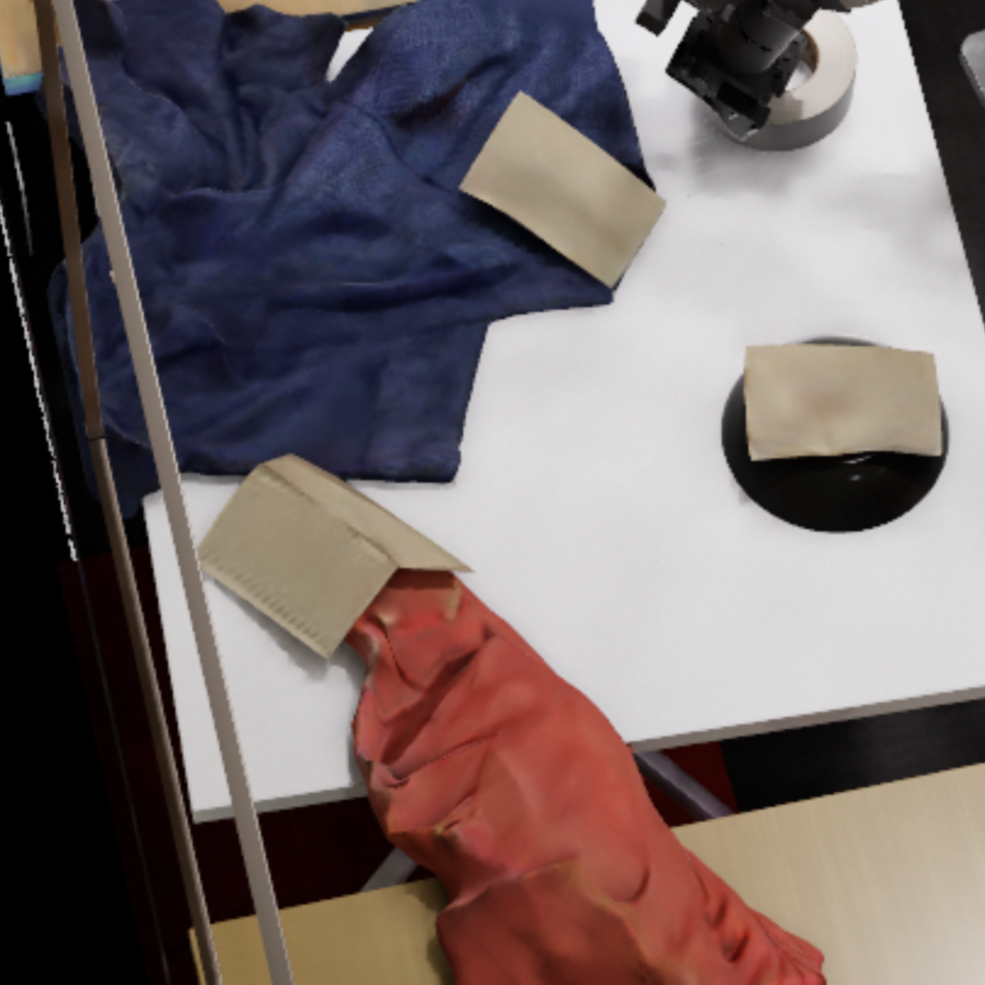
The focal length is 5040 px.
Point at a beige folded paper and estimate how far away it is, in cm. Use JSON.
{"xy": [325, 537], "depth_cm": 431.7}
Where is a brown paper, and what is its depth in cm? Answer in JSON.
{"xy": [888, 388], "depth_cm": 436.1}
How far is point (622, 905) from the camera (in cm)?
408.4
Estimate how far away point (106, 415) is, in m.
4.380
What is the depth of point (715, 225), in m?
4.522
